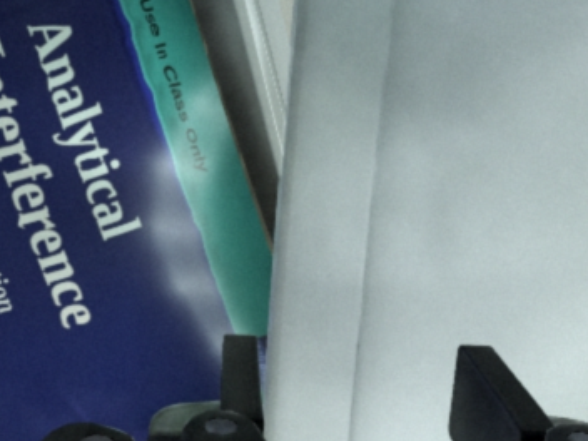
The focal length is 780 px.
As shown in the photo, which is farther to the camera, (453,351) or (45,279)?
(45,279)

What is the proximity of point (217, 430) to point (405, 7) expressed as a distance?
0.419 feet

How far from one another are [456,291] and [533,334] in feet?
0.087

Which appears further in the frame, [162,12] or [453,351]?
[162,12]

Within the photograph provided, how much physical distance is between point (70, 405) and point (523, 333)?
175 mm

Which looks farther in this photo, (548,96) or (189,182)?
(189,182)

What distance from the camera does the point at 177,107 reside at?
277mm

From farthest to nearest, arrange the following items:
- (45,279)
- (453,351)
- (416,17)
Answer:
1. (45,279)
2. (453,351)
3. (416,17)

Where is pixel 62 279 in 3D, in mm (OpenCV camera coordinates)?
(-87, 22, 291)

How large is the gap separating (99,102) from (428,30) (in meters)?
0.126

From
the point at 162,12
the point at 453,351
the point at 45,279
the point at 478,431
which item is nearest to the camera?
the point at 478,431

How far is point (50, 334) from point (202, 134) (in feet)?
0.319

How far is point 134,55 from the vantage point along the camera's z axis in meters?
0.272

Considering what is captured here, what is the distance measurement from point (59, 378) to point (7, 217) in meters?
0.066

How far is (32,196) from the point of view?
0.924 ft

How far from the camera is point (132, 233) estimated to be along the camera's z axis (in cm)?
28.8

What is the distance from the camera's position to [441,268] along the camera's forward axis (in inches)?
8.79

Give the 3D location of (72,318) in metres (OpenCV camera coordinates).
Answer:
(-0.084, 0.037, 0.295)

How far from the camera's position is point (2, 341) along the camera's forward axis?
0.296 meters

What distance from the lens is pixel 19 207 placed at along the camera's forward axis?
282 millimetres

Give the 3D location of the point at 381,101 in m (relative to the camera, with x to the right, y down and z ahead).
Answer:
(0.023, -0.031, 0.206)

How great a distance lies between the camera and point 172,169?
28.3 cm

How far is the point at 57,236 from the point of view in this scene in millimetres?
286
